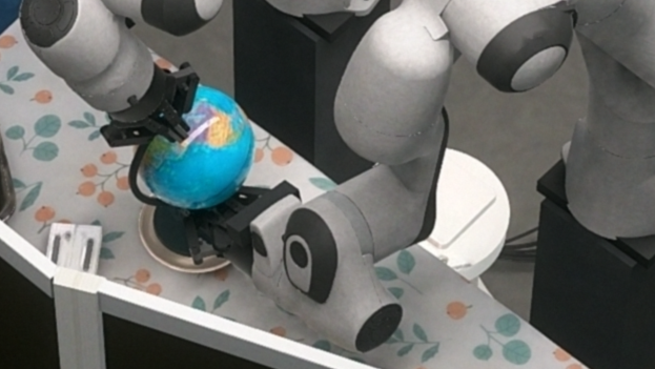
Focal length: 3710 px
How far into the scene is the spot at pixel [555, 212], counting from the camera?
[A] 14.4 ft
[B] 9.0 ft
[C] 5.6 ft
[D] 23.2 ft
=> A
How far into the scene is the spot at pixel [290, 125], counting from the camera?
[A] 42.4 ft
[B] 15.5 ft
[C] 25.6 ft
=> B
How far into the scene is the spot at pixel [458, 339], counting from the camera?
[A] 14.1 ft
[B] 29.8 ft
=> A
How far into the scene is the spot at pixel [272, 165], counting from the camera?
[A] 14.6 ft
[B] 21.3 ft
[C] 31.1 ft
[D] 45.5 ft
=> A
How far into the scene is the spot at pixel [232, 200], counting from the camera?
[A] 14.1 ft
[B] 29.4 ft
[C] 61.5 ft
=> A
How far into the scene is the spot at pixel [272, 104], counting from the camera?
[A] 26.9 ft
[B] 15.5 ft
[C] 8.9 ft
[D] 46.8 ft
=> B
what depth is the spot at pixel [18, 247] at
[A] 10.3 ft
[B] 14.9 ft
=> A
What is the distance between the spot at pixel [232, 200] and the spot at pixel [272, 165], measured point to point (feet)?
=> 0.5 ft
